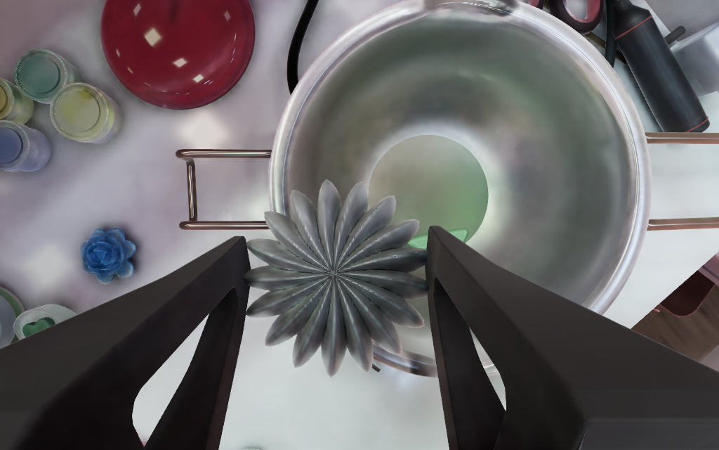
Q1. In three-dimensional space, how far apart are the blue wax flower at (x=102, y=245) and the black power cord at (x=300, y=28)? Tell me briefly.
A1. Just about 7.2 inches.

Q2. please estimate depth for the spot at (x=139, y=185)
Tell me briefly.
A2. Roughly 11.6 inches from the viewpoint.

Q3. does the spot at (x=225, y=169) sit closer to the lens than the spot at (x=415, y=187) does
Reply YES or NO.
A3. NO

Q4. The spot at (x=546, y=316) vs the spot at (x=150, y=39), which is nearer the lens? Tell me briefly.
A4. The spot at (x=546, y=316).

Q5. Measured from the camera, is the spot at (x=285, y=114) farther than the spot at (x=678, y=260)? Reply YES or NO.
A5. NO

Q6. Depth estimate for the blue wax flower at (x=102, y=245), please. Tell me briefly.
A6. It's about 11.1 inches away.

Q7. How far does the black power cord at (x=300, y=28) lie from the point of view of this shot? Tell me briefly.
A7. About 10.8 inches.

